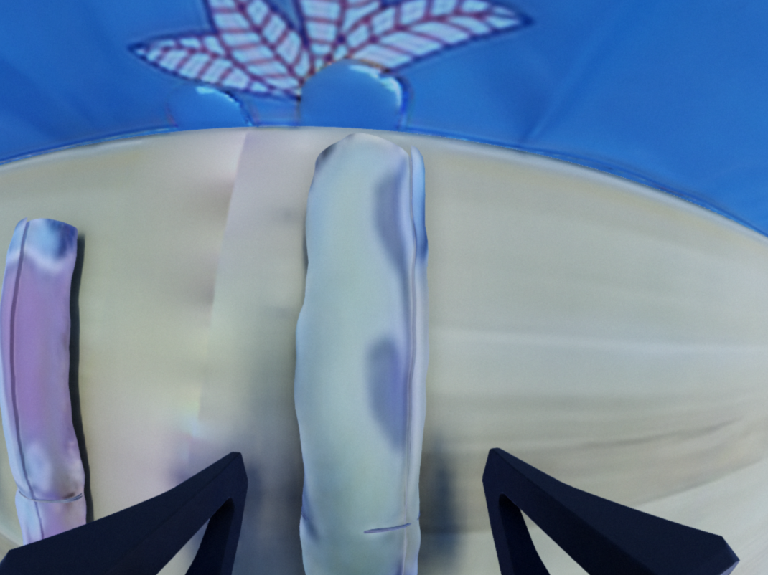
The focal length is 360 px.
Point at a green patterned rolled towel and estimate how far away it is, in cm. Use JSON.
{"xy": [365, 555], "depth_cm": 9.9}
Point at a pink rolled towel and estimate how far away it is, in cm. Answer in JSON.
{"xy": [41, 415], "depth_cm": 11.7}
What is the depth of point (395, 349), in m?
0.11
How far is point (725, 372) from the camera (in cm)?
13.6
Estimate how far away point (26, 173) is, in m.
0.17
